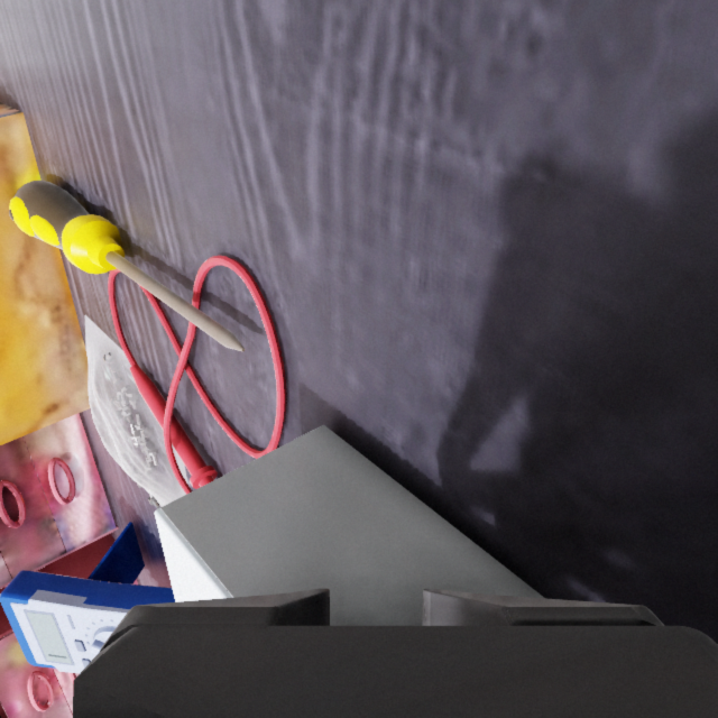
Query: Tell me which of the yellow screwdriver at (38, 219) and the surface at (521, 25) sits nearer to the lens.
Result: The surface at (521, 25).
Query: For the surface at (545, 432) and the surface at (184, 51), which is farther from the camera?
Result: The surface at (184, 51).
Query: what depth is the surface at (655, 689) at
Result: Approximately 0.067 meters.
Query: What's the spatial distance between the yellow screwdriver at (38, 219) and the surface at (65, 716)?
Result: Approximately 0.466 meters.
